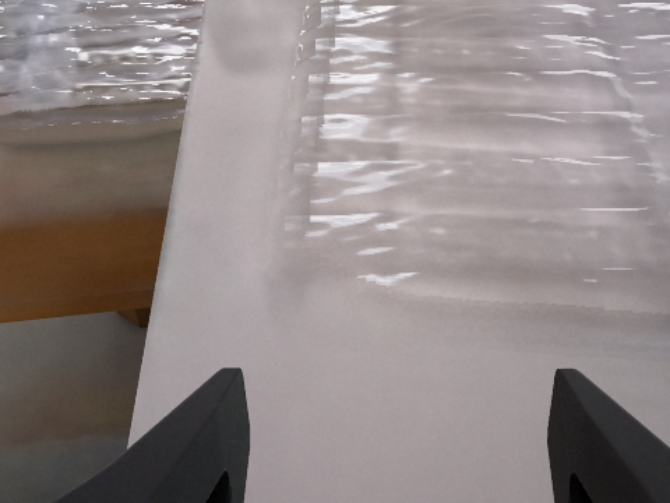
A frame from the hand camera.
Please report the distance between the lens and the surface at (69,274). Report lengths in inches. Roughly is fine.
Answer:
Approximately 32 in.
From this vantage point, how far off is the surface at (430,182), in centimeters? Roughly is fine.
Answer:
The depth is 39 cm.
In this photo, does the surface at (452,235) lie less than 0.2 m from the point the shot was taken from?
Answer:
No
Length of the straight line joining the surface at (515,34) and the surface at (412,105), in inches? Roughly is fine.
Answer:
Just about 4 in.
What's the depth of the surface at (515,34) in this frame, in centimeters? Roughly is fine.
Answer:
Roughly 49 cm from the viewpoint.
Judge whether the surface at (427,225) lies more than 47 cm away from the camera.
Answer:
No
